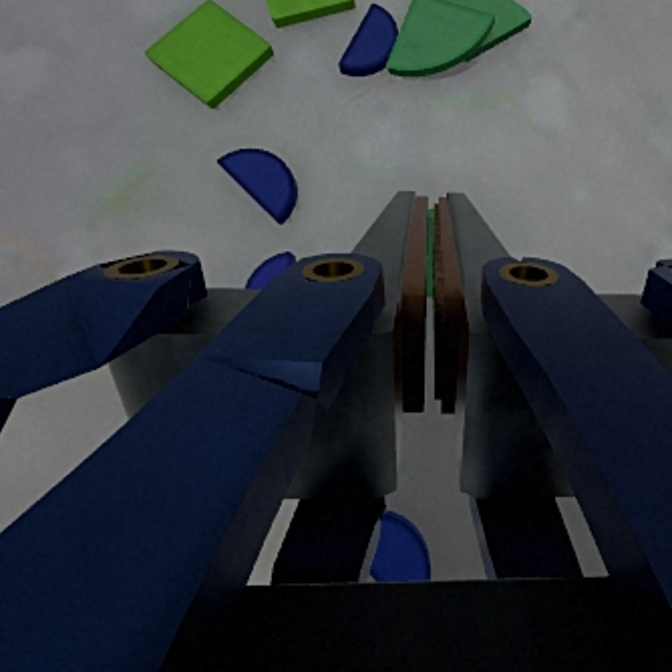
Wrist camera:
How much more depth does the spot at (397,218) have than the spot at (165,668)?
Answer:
5.6 cm.
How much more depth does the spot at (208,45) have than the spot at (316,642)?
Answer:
10.5 cm.
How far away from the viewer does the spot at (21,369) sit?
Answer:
3.6 cm.
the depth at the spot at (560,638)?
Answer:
1.7 cm.
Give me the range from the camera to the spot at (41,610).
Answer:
1.9 cm.
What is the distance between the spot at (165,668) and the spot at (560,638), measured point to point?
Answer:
1.5 cm.
